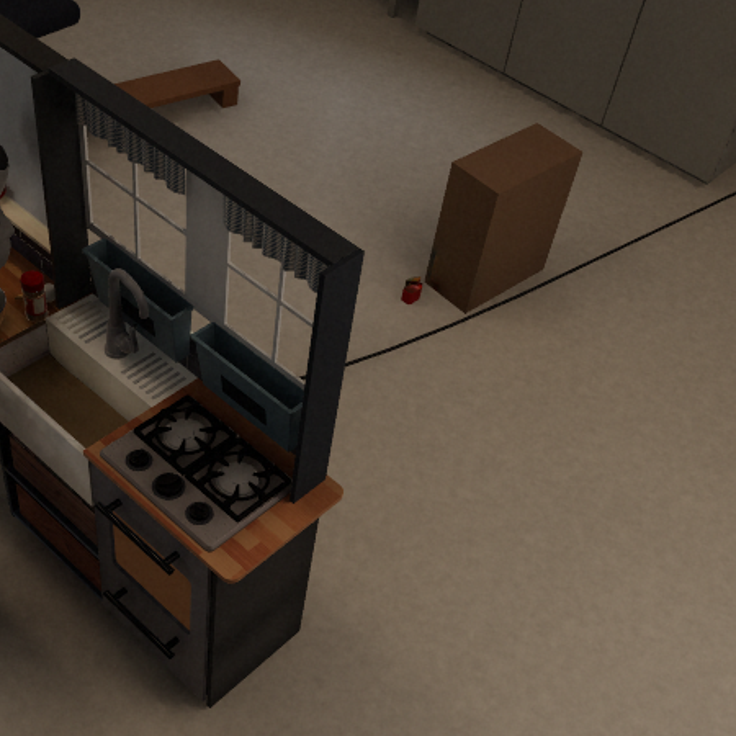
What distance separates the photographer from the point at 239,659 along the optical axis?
81.96 inches

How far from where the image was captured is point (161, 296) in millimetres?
1972

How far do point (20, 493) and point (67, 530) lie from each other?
170 mm

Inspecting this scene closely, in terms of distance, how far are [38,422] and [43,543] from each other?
1.604ft

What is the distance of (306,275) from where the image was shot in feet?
5.366

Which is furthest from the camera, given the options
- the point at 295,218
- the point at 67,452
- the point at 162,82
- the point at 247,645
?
the point at 162,82

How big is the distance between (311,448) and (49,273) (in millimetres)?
761

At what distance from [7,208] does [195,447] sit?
65.7 cm

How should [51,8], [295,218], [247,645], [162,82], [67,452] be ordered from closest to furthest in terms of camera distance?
[295,218] → [67,452] → [247,645] → [51,8] → [162,82]

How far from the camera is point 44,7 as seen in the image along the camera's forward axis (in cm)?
297.5

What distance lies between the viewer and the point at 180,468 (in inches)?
72.51

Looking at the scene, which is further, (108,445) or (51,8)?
(51,8)

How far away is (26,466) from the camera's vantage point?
2.184m

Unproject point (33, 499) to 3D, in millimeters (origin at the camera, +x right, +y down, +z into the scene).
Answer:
(-729, 286, 2247)

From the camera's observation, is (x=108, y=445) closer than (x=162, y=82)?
Yes

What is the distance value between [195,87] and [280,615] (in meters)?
2.083

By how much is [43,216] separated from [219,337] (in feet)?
1.572

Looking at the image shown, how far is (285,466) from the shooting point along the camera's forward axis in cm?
190.6

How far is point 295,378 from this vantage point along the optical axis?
5.919ft

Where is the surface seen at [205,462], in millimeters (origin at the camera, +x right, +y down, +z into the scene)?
(-291, 168, 1860)

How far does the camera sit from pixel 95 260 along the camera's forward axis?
77.23 inches

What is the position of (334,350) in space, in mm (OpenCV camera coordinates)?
(-54, -26, 1636)
